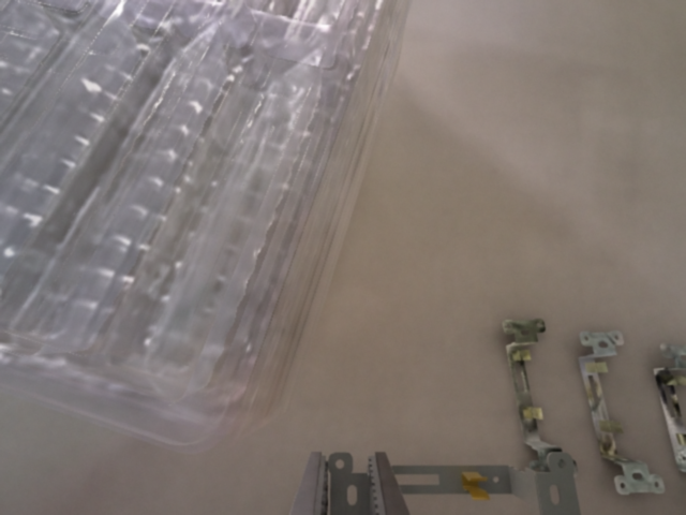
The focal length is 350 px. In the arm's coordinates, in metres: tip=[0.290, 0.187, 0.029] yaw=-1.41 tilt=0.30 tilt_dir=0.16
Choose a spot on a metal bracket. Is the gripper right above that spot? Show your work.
Metal bracket: pixel (609, 338)
Where the gripper would land: (346, 439)
Offset right in the image ≈ 0.192 m
Offset up in the image ≈ 0.069 m
Image right, in the arm's axes = (cos(yaw), sin(yaw)) = (cos(-1.41), sin(-1.41)) = (0.160, -0.987)
Image up, in the arm's axes = (-sin(yaw), cos(yaw)) = (0.987, 0.160)
Move = offset right × image right + offset up × image up = 0.192 × (0.160, -0.987) + 0.069 × (0.987, 0.160) = (0.099, -0.178) m
New position = tip + move = (0.290, 0.187) + (0.099, -0.178) = (0.389, 0.009) m
Distance to move = √(0.099² + (-0.178)²) = 0.204 m
Lined up (within 0.02 m)? 0.204 ≥ 0.02, so no
